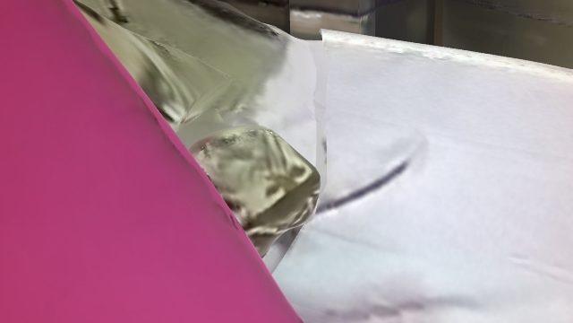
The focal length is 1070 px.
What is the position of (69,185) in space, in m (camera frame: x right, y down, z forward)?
(-0.119, 0.013, 0.587)

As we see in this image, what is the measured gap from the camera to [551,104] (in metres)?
0.807

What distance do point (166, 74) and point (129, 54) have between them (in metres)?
0.036

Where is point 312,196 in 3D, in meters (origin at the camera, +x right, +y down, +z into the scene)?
(0.017, 0.024, 0.716)

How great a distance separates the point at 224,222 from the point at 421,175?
16.0 cm

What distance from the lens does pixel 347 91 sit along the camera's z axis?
810 millimetres

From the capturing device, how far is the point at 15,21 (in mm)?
654

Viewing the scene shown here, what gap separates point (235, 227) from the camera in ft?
2.211

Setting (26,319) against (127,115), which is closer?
(26,319)

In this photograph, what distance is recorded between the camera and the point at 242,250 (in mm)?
662

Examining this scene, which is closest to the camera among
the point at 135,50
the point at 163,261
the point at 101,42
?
the point at 163,261

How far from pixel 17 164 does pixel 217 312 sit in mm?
139

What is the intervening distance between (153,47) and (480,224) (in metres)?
0.275

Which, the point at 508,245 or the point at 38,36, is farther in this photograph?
the point at 508,245

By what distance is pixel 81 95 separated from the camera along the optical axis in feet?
2.106

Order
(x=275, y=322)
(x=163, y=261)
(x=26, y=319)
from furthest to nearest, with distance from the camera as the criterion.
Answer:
(x=275, y=322) > (x=163, y=261) > (x=26, y=319)

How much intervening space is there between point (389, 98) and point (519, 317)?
0.191 m

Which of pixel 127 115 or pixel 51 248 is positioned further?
pixel 127 115

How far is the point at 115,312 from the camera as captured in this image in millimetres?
562

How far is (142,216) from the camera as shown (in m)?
0.610

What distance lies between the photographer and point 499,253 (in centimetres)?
72.8

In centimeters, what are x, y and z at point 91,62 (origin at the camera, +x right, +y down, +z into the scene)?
(-12.3, -6.2, 67.3)

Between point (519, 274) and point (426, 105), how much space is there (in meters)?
0.150
